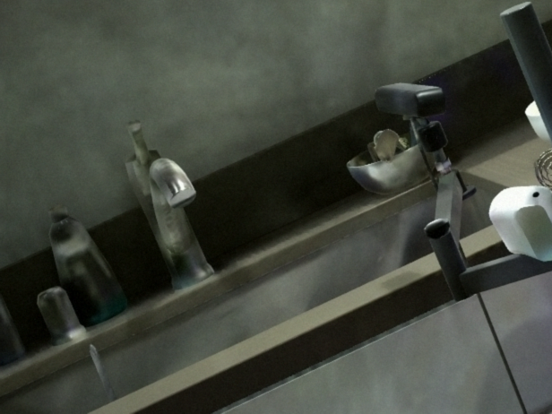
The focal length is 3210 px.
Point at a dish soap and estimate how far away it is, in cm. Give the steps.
Pixel: (78, 254)
Edges: (52, 208), (107, 319)
Size in pixels = √((107 - 52)² + (319 - 208)²) = 124 px
Real size ≈ 16.0 cm
Depth = focal length · real size / size in pixels = 3210 · 16.0 / 124 = 414.2 cm
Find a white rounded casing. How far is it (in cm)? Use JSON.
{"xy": [540, 235], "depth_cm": 321.4}
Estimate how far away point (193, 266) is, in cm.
415.4
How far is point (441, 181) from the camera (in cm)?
361.4
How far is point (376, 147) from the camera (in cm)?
414.0
